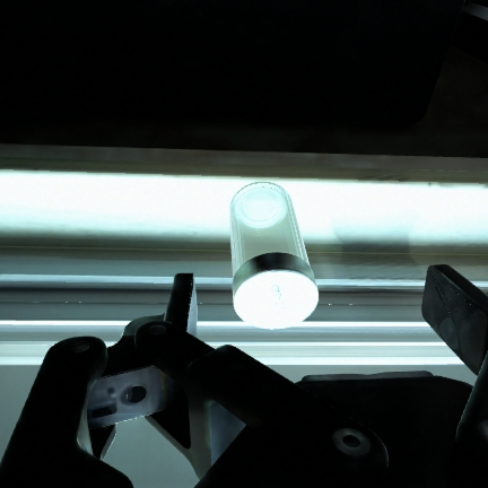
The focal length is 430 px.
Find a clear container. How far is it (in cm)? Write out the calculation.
Position in the image: (258, 215)
Edges: (230, 232), (298, 220)
Apparent span = √((298 − 230)² + (232 − 220)²) = 69 px
Actual span ≈ 4.0 cm
Depth = focal length × actual span ÷ apparent span = 430 × 4.0 ÷ 69 = 24.9 cm
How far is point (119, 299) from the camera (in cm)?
29.3
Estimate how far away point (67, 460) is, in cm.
7.3
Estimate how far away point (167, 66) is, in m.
0.41
